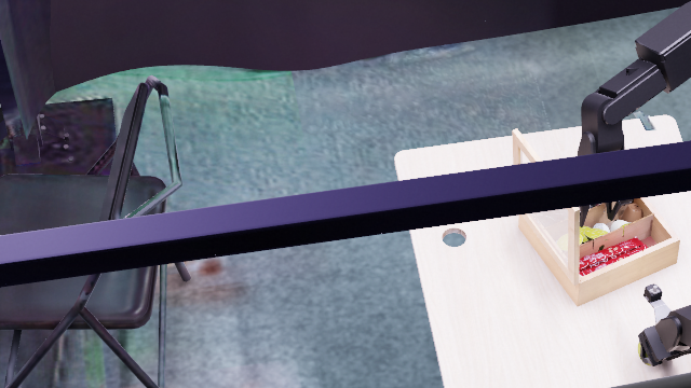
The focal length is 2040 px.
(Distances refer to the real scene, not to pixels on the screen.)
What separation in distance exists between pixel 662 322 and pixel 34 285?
1.380 meters

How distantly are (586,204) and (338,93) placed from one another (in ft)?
10.117

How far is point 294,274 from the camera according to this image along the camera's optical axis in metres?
4.822

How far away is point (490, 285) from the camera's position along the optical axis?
399.7 cm

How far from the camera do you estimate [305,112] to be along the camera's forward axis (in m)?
5.160

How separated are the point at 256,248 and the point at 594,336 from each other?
6.223 ft

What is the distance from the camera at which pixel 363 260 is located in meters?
4.843

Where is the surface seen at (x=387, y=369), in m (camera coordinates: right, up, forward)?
(0.095, -0.399, 4.635)

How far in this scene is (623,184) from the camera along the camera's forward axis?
2125mm

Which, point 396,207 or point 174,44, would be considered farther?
point 174,44

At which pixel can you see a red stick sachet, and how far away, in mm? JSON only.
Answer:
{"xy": [609, 250], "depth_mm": 3990}

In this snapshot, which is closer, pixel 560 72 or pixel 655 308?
pixel 655 308

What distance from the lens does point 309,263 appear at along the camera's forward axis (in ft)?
15.885

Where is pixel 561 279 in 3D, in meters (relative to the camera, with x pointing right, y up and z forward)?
(0.423, -0.168, 3.974)

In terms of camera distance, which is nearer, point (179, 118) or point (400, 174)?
point (400, 174)

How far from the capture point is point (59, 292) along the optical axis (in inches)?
169.61

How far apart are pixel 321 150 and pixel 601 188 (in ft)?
9.748

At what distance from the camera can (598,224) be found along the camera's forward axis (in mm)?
4039
